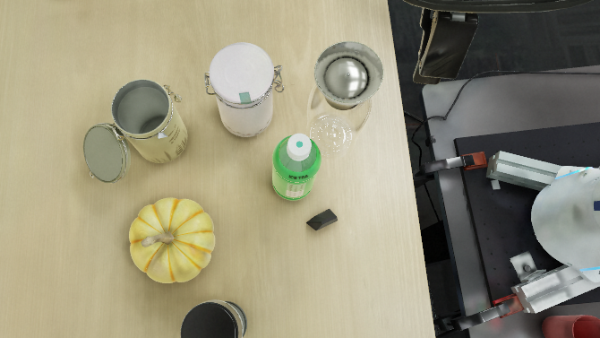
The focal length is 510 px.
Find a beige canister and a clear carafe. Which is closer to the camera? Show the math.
Beige canister: pixel (147, 99), depth ≈ 80.8 cm
Clear carafe: pixel (333, 137), depth ≈ 72.1 cm
Depths: 72.1 < 80.8
Closer: clear carafe
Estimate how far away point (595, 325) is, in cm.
76.1
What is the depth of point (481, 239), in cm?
87.0
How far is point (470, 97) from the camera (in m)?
0.95
